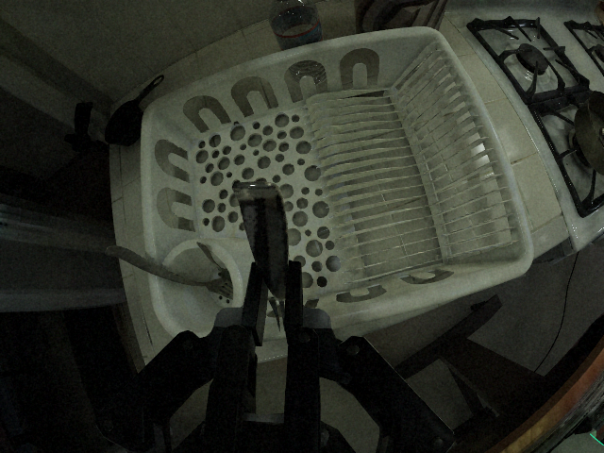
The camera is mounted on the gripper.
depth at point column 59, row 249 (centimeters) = 107.5
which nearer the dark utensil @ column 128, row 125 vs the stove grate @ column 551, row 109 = stove grate
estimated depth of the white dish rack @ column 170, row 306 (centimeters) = 29.9
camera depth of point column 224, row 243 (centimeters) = 31.5
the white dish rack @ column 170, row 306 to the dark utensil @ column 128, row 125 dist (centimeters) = 42.4
